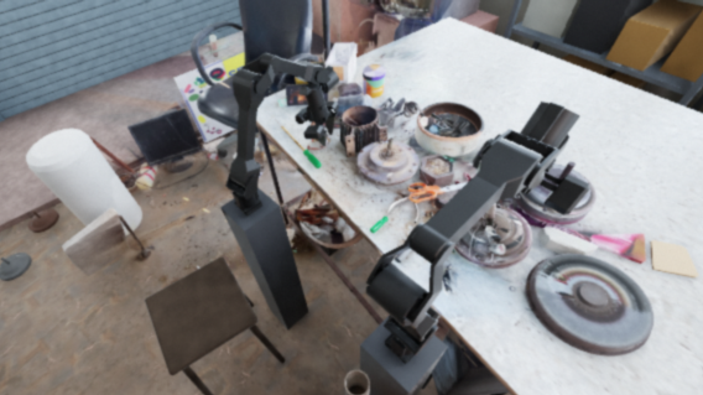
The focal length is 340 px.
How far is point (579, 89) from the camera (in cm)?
128.6
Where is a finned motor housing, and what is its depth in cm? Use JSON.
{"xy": [362, 119], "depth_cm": 123.1}
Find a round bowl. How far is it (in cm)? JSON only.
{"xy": [443, 131], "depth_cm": 111.8}
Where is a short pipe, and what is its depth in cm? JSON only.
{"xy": [358, 378], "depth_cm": 82.1}
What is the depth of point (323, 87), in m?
1.10
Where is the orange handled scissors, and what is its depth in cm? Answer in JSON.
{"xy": [433, 190], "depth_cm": 102.5}
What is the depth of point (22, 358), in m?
1.76
